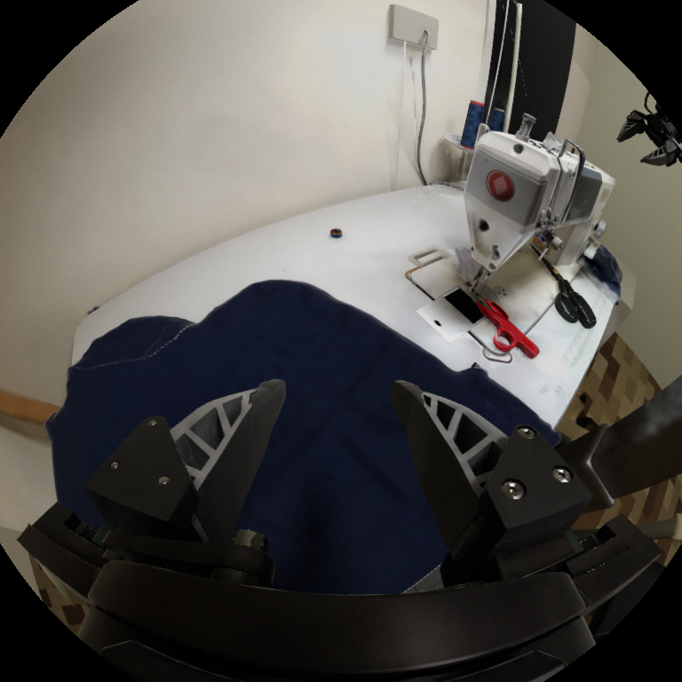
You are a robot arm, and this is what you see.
Which gripper-frame move puts the fingers right at the white sewing machine near 534,199? Use cm. A rough figure will do. Use a full sentence.
=> Measured from the fingertips in the gripper frame, the white sewing machine near 534,199 lies 18 centimeters right, 13 centimeters up and 12 centimeters forward.
how far is the hand from the black scissors near 572,317 at the finger tips
Use cm. A rough figure will do. Use a full sentence.
=> The straight-line distance between the gripper tips and the black scissors near 572,317 is 43 centimeters.
Which ways, and how much each, should the gripper shift so its fingertips land on point 311,528? Use cm. A rough figure will do. Use a full sentence.
=> Relative to the gripper's fingertips, point 311,528 is positioned 2 centimeters left, 14 centimeters down and 2 centimeters forward.
What's the horizontal offset of the red thread snips near 497,312 from the tool tip in this view? Use cm. A rough figure will do. Use a full sentence.
=> In the left-right direction, the red thread snips near 497,312 is displaced from the claw by 21 centimeters right.
Say how far the tool tip is from the sewing machine slide plate near 445,324. Use cm. A rough figure will do. Use a full sentence.
=> The sewing machine slide plate near 445,324 is located 25 centimeters from the end effector's fingertips.
right shift needed to reach point 321,321?
=> no
